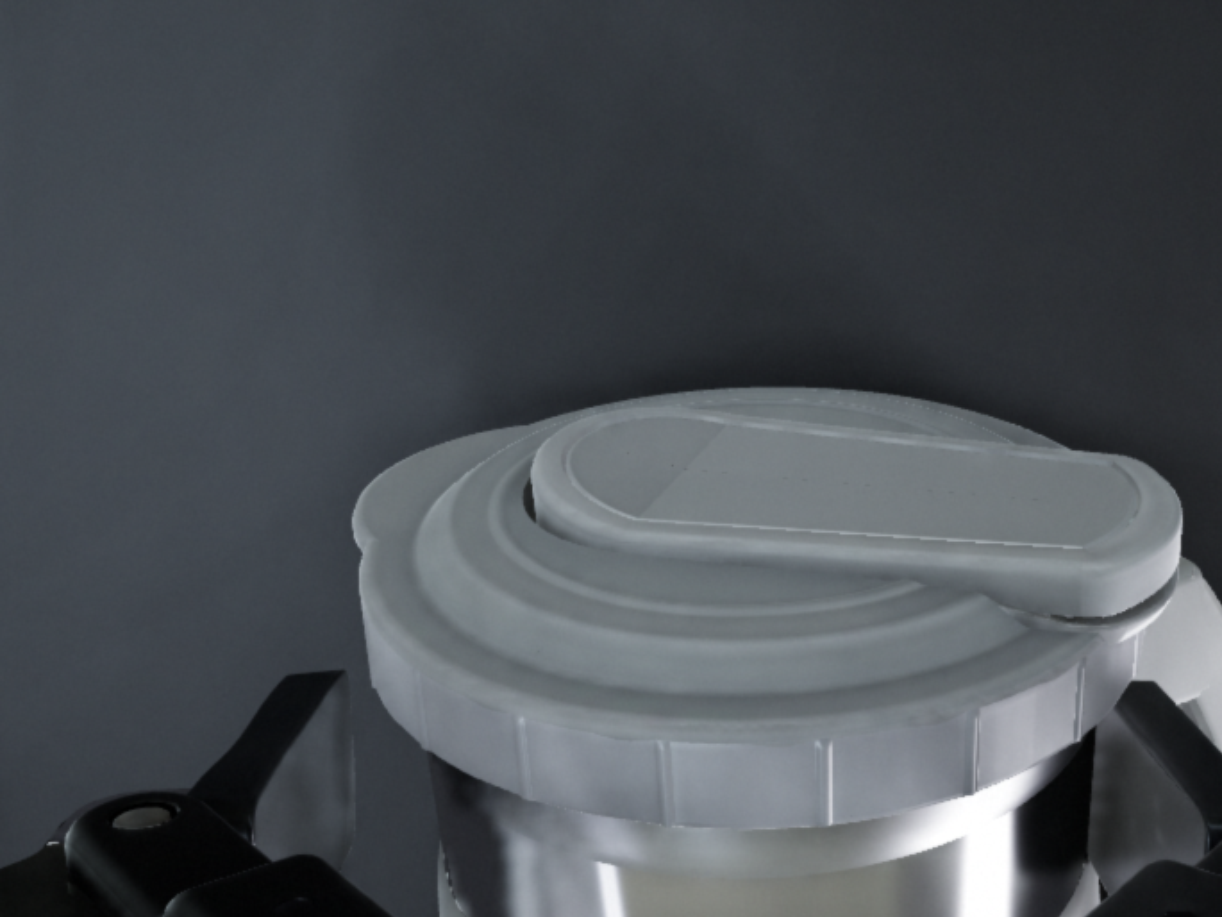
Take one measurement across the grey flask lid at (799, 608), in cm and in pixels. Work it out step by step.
True size ≈ 8.0 cm
Edges: (363, 608), (1164, 608)
Apparent size = 1164 - 363 = 801 px
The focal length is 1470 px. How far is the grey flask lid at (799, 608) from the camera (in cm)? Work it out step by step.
Depth = focal length × true size / apparent size = 1470 × 8.0 / 801 = 14.7 cm
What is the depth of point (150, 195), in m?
0.20
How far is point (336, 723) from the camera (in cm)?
16.3
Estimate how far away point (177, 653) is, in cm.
22.6
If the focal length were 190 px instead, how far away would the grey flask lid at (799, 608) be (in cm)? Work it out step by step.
Depth = focal length × true size / apparent size = 190 × 8.0 / 801 = 1.9 cm
